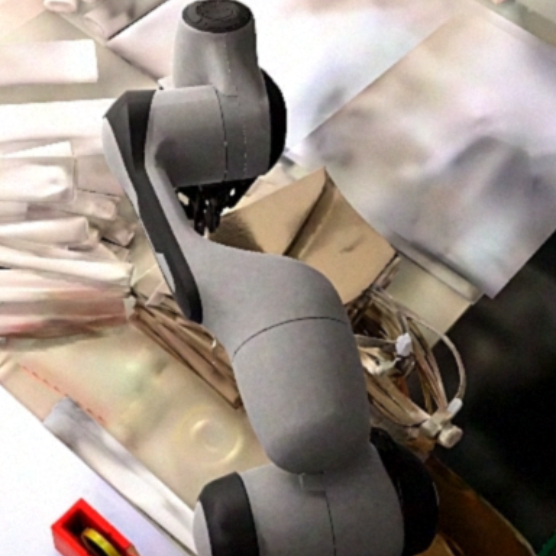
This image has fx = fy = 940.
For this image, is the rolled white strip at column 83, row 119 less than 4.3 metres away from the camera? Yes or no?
Yes.
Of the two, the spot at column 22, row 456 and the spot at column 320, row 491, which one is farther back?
The spot at column 22, row 456.
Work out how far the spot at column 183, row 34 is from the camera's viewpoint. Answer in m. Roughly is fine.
0.9 metres.
